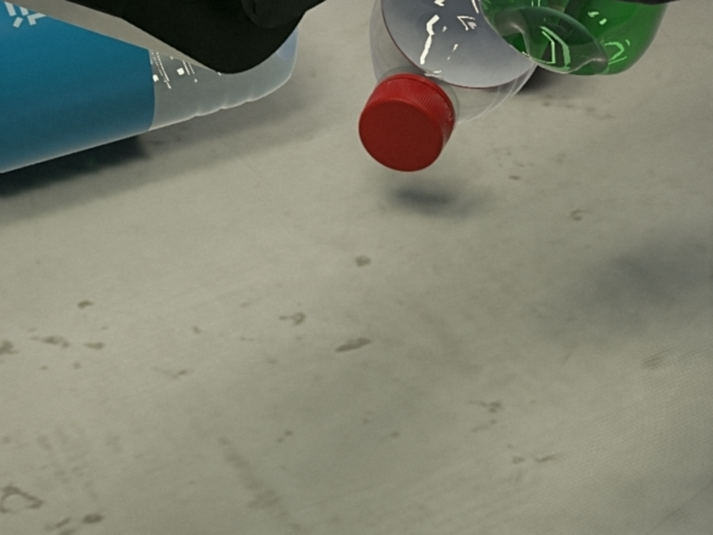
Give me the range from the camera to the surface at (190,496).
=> 68 cm
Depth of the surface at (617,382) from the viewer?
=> 72 cm
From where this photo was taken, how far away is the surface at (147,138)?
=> 83 cm
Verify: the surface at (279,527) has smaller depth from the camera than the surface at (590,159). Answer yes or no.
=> Yes
